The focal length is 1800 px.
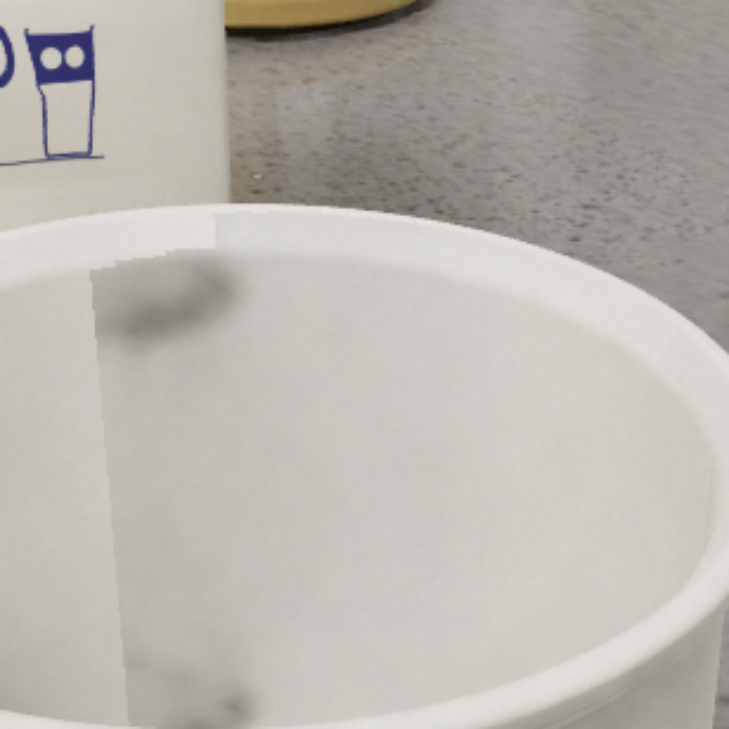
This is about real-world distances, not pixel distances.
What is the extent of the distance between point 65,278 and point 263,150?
0.259 meters

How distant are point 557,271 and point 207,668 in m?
0.072

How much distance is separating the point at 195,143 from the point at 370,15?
268 millimetres

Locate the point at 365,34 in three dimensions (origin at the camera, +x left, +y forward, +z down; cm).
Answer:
(0.0, 53.6, -9.8)

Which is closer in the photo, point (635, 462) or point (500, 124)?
point (635, 462)

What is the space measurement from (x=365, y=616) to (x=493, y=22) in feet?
1.170

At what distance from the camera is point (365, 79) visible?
0.501 m

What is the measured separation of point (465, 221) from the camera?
41.5 centimetres

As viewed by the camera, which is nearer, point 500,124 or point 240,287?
point 240,287

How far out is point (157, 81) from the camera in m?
0.273

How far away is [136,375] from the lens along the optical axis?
0.206 metres

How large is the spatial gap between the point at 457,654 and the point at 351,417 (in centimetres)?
3.3

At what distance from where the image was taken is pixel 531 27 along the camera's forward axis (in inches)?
21.46

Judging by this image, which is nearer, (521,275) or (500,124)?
(521,275)

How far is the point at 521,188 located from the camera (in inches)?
17.05

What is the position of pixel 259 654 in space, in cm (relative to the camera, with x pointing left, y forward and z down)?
(1.3, 22.6, 3.6)

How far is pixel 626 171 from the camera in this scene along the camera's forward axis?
0.443 m

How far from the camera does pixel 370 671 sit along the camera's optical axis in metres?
0.225

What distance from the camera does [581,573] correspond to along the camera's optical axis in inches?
7.80

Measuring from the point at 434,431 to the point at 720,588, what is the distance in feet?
0.238

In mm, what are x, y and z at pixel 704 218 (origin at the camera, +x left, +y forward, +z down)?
(-80, 418, -34)
